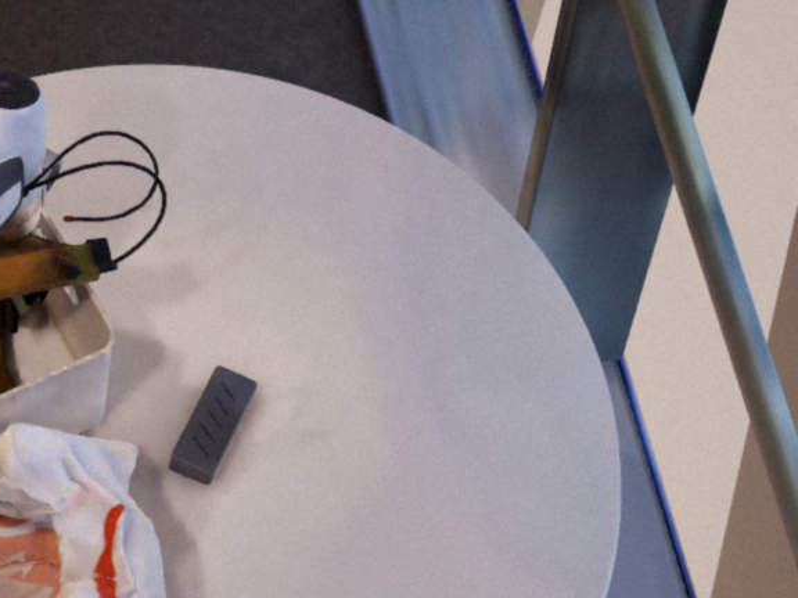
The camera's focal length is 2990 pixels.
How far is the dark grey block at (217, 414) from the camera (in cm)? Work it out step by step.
True span ≈ 12.8 cm
Endpoints: (186, 477), (238, 374)
Span in the image = √((238 − 186)² + (477 − 374)²) = 115 px
Depth = focal length × true span / span in the image = 2990 × 12.8 / 115 = 332.8 cm
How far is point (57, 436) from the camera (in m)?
2.932
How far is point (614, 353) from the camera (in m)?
4.108
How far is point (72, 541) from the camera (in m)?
2.938
